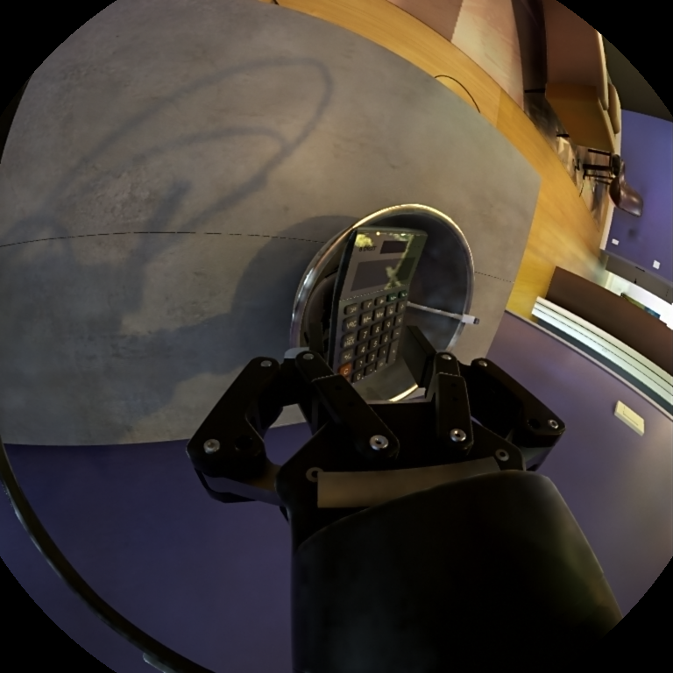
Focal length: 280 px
> What's the distance from my viewpoint to the point at 282,402? Round it. Reply in plain English.
The camera is 12 centimeters from the point at 282,402.
> hey which is further back, the point at 619,428 or the calculator located at 378,291
Reply in plain English.
I think the point at 619,428.
> How far is the calculator located at 378,291 away from the point at 619,428? Round it. Reply in plain English.
About 77 centimeters apart.
> Distance of the point at 357,592 from the lens? Round it. Reply in plain English.
The camera is 3 centimeters from the point at 357,592.
> How far is the point at 131,426 from me, looking through this camera? Round it. Reply in plain English.
Its depth is about 23 centimeters.
